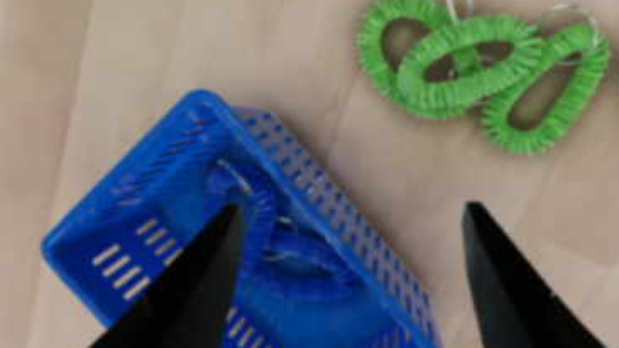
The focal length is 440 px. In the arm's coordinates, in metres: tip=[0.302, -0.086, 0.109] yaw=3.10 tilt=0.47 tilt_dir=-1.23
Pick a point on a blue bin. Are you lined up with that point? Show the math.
Blue bin: at (301, 184)
Where the gripper would land: (392, 140)
Error right in the image ≈ -0.031 m
Error up in the image ≈ -0.009 m
Image right, in the arm's axes = (cos(yaw), sin(yaw)) = (cos(3.10), sin(3.10)) = (-0.999, 0.042)
Image up, in the arm's axes = (-sin(yaw), cos(yaw)) = (-0.042, -0.999)
Move = error right * image right + error up * image up = -0.031 * (-0.999, 0.042) + (-0.009) * (-0.042, -0.999) = (0.031, 0.008) m
Goal = tip + move = (0.302, -0.086) + (0.031, 0.008) = (0.333, -0.078) m
Length of the move = sqrt(0.031^2 + 0.008^2) = 0.032 m
Lined up (within 0.02 m)? 0.032 >= 0.02, so no
